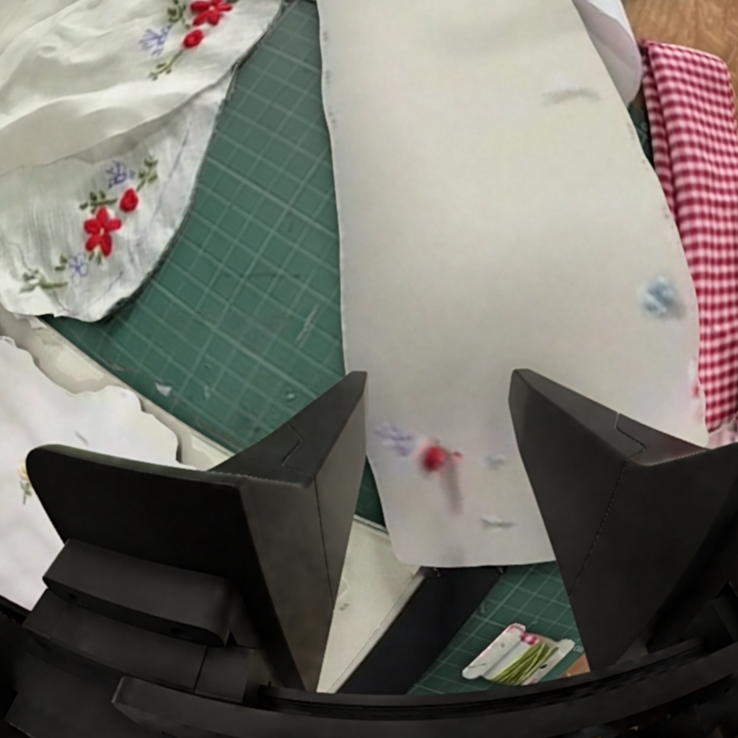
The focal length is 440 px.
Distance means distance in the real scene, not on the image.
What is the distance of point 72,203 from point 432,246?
14.8 cm

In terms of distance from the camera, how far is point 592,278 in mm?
134

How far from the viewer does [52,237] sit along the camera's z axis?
0.478 feet

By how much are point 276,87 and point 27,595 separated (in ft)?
0.95

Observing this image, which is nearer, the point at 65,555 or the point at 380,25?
the point at 65,555

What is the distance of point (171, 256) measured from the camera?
0.485 ft

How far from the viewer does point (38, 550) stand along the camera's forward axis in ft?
0.55

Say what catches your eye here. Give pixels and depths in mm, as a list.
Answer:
- rounded white fabric (109, 9): 128 mm

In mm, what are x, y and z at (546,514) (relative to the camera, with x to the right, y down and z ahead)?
(37, 33, 86)

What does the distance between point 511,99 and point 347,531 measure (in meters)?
0.14

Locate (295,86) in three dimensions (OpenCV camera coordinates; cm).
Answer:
(-2.9, -10.3, 13.6)

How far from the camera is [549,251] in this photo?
134mm

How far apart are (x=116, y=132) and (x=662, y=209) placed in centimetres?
21.2

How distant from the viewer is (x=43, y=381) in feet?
0.50

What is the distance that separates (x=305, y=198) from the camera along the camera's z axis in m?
0.14

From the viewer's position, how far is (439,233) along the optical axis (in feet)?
0.45

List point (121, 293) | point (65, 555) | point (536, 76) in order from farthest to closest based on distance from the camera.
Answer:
point (121, 293) → point (536, 76) → point (65, 555)

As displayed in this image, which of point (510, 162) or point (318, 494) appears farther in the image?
point (510, 162)
